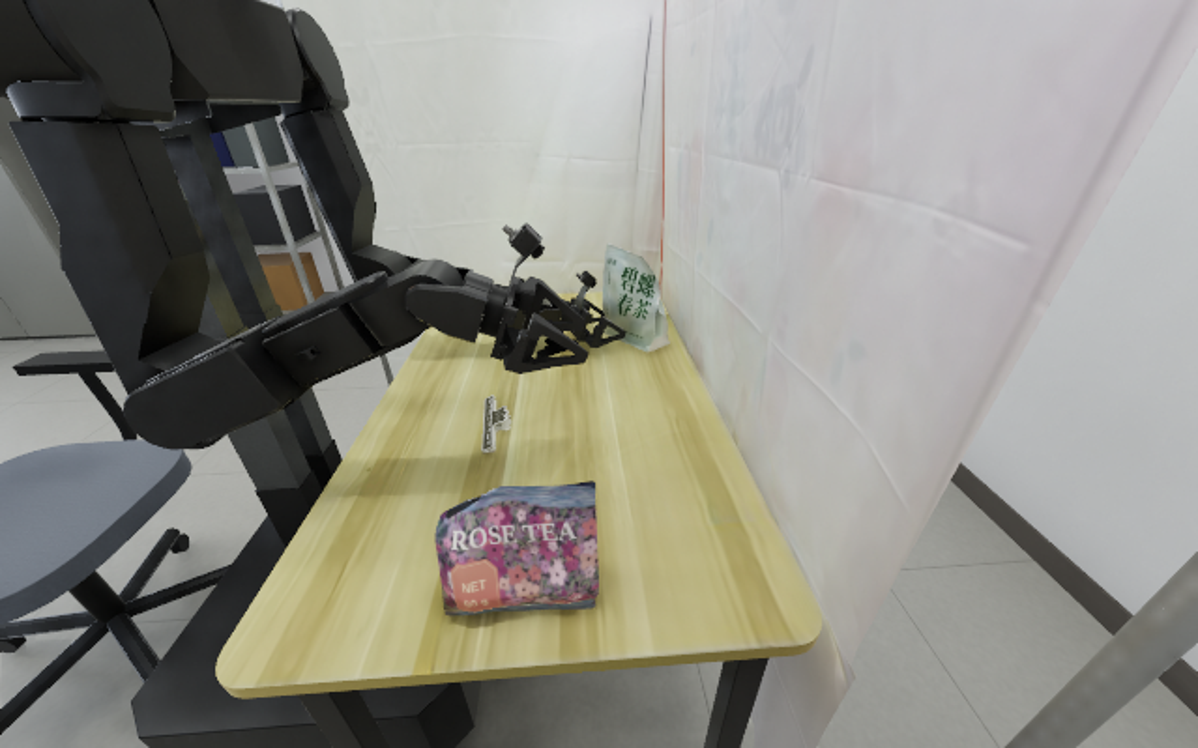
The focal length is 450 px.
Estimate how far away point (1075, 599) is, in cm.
125.3
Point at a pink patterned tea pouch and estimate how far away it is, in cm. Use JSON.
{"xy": [543, 571], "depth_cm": 45.6}
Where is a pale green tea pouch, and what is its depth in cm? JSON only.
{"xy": [620, 285], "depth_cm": 97.3}
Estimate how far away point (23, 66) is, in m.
0.363
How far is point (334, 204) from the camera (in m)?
0.788
